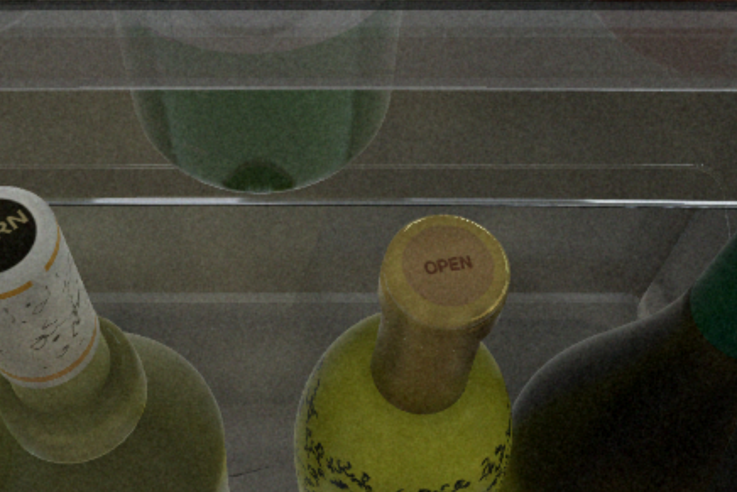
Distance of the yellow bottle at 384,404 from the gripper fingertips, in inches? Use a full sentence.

The distance separating the yellow bottle at 384,404 from the fingertips is 6.8 in.

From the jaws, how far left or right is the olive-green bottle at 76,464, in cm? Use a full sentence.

The sideways correction needed to align the end effector with the olive-green bottle at 76,464 is 6.3 cm to the left.

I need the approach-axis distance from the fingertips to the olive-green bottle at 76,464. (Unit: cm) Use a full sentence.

Along the gripper's pointing direction, the olive-green bottle at 76,464 lies ahead of the fingertips by 11.0 cm.

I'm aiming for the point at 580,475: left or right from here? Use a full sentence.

Compared with the jaws, the point at 580,475 is off to the right.

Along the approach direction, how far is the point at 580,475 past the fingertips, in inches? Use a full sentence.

The approach depth from the fingertips to the point at 580,475 is about 4.5 in.

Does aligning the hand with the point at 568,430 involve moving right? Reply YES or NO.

YES

